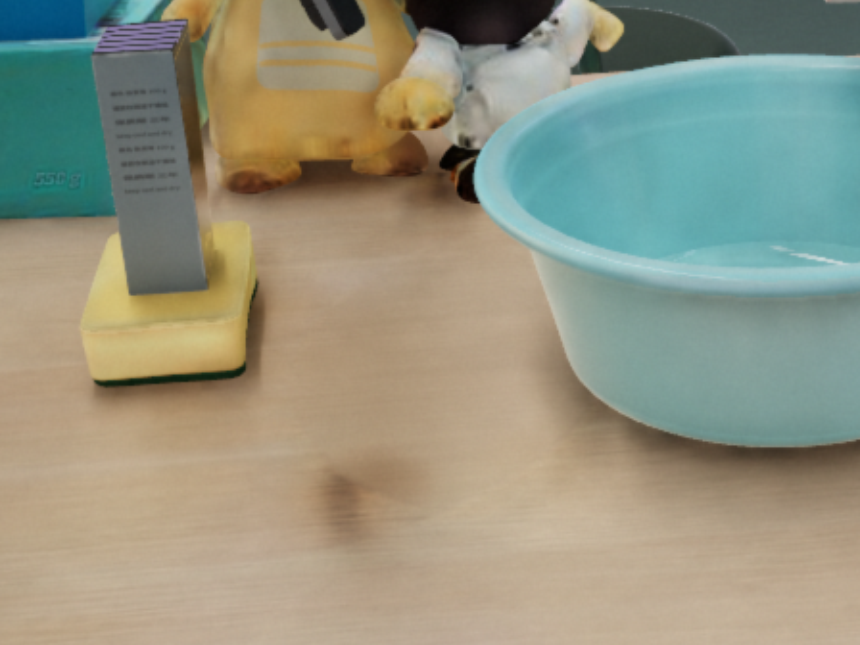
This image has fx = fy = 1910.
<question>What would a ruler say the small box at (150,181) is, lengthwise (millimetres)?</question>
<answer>112</answer>
